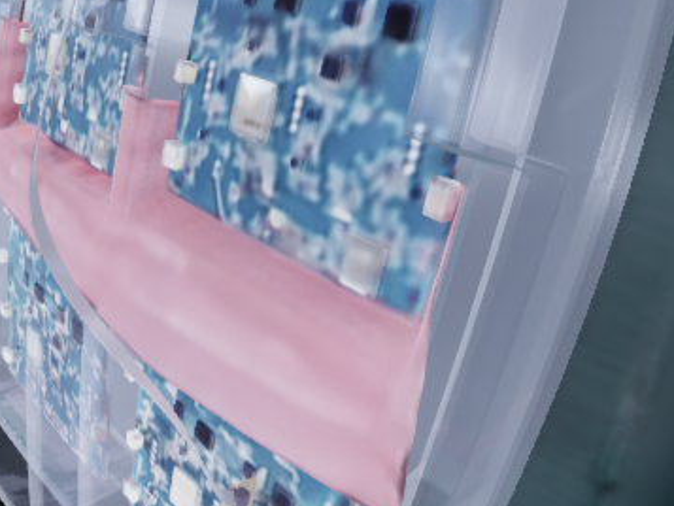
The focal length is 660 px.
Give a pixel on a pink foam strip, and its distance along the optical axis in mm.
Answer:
(157, 276), 215 mm

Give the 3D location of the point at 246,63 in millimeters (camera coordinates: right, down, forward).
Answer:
(-28, -58, 195)

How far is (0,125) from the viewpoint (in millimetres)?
298

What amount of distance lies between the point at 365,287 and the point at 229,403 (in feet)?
0.18

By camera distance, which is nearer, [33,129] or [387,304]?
[387,304]

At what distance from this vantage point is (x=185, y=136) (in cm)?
21.7

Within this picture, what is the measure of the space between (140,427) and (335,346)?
129mm

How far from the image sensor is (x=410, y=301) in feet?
0.55

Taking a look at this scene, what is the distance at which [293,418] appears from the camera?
0.18 meters

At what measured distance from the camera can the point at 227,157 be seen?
0.20 meters

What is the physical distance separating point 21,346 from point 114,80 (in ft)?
0.58

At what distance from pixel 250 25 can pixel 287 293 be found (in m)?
0.08

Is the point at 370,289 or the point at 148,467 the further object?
the point at 148,467

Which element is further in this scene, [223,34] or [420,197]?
[223,34]

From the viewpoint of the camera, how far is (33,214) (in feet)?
0.65

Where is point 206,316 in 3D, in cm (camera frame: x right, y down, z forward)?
(-4.0, 2.0, 20.0)

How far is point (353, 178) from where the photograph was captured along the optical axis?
0.573 ft

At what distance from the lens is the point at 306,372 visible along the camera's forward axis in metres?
0.17
